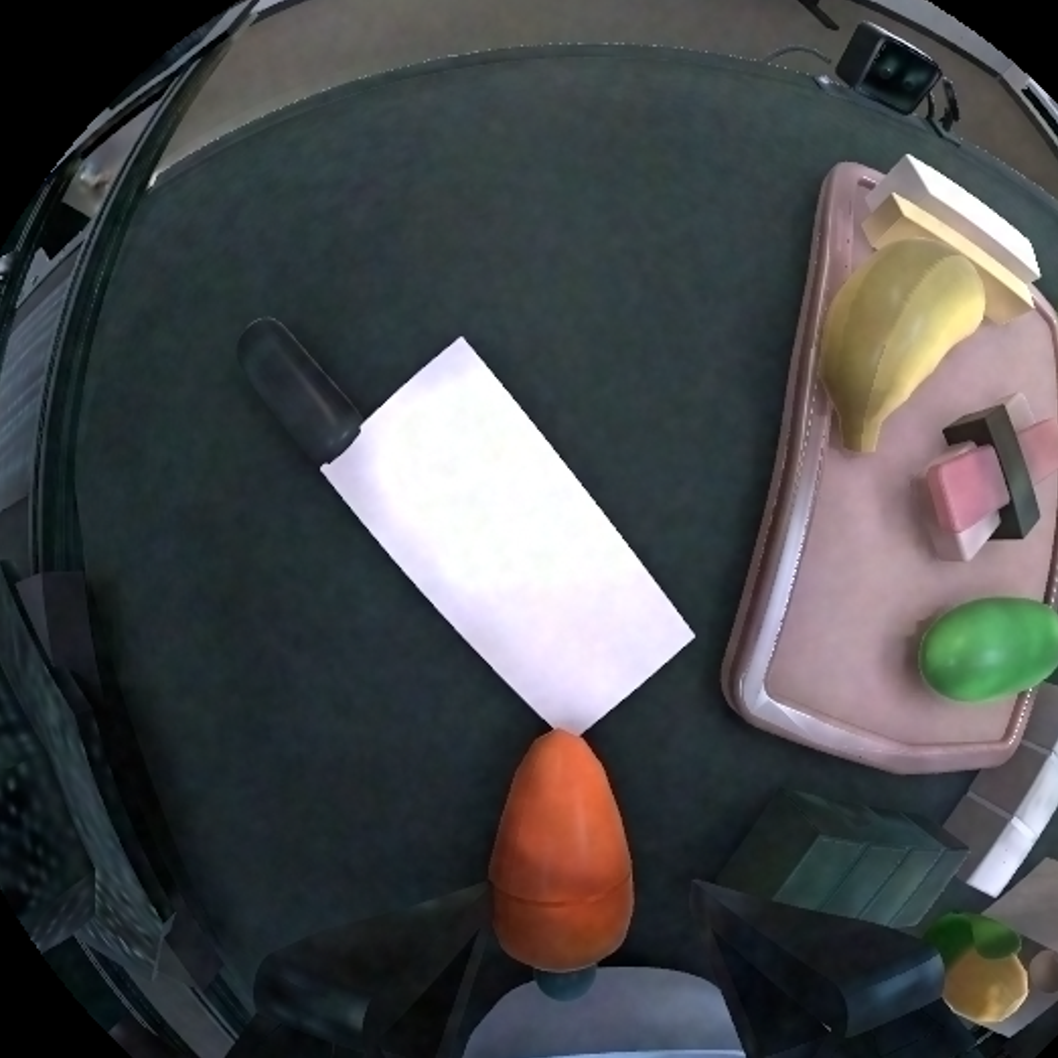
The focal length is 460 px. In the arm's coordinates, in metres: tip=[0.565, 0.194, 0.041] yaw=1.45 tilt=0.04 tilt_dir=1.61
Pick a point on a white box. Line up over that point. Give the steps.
White box: pixel (1002, 811)
Where the gripper would land: (589, 844)
Error right in the image ≈ 0.166 m
Error up in the image ≈ -0.012 m (measured in the arm's xy plane; from this camera angle, the point appears above the landing spot)
Image right, in the arm's axes = (cos(yaw), sin(yaw)) = (cos(1.45), sin(1.45)) = (0.121, 0.993)
Image up, in the arm's axes = (-sin(yaw), cos(yaw)) = (-0.993, 0.121)
Move = error right × image right + error up × image up = 0.166 × (0.121, 0.993) + (-0.012) × (-0.993, 0.121) = (0.032, 0.163) m
Target = tip + move = (0.565, 0.194) + (0.032, 0.163) = (0.597, 0.357) m
Distance to move = √(0.032² + 0.163²) = 0.166 m
Lined up before moving (within 0.02 m)? 0.166 ≥ 0.02, so no
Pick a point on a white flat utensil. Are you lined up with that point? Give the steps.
White flat utensil: pixel (438, 501)
Where the gripper would land: (589, 844)
Error right in the image ≈ -0.040 m
Error up in the image ≈ 0.103 m
Image right, in the arm's axes = (cos(yaw), sin(yaw)) = (cos(1.45), sin(1.45)) = (0.121, 0.993)
Image up, in the arm's axes = (-sin(yaw), cos(yaw)) = (-0.993, 0.121)
Move = error right × image right + error up × image up = -0.040 × (0.121, 0.993) + 0.103 × (-0.993, 0.121) = (-0.107, -0.027) m
Target = tip + move = (0.565, 0.194) + (-0.107, -0.027) = (0.458, 0.167) m
Distance to move = √((-0.107)² + (-0.027)²) = 0.110 m
Lined up (within 0.02 m)? 0.110 ≥ 0.02, so no
